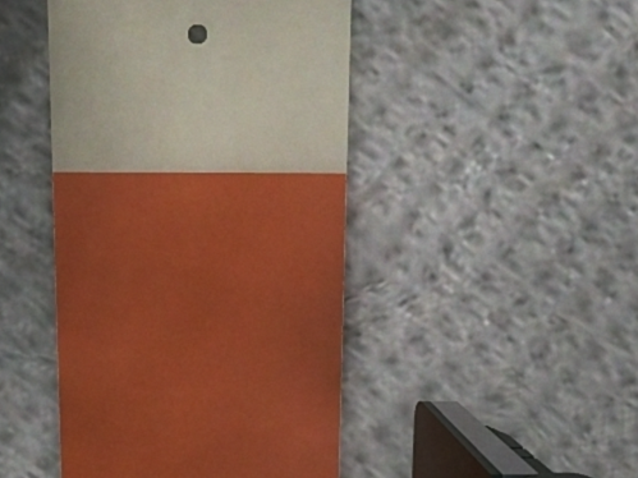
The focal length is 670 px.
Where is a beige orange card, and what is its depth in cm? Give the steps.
Location: (160, 191)
Opposite edges: (56, 286), (343, 293)
Apparent span = √((343 − 56)² + (293 − 286)²) = 287 px
Actual span ≈ 6.7 cm
Depth = focal length × actual span / apparent span = 670 × 6.7 / 287 = 15.6 cm
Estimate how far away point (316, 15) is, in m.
0.15
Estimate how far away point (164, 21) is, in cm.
14.7
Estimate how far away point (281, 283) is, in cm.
15.5
